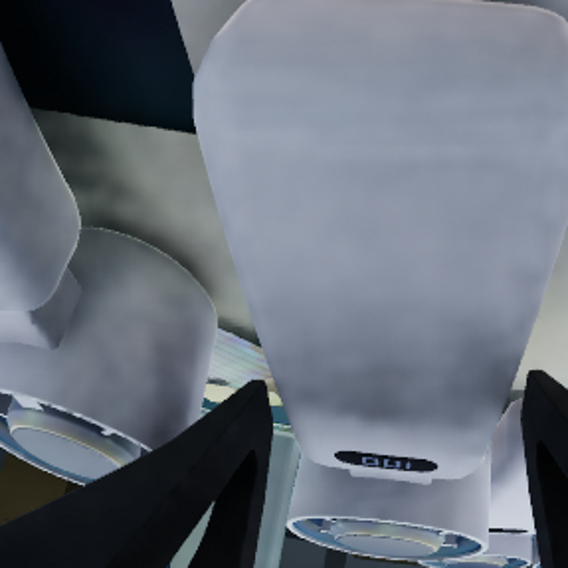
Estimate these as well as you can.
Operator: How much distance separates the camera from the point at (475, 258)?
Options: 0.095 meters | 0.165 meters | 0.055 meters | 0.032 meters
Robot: 0.055 meters
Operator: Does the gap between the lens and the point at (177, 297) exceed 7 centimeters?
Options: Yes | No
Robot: Yes
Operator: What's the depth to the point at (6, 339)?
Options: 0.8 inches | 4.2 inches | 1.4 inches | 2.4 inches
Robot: 4.2 inches
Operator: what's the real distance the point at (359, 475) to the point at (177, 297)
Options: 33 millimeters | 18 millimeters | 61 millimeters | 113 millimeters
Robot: 61 millimeters
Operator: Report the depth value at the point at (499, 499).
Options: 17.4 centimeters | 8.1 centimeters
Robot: 17.4 centimeters
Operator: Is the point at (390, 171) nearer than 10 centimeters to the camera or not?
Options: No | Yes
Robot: Yes
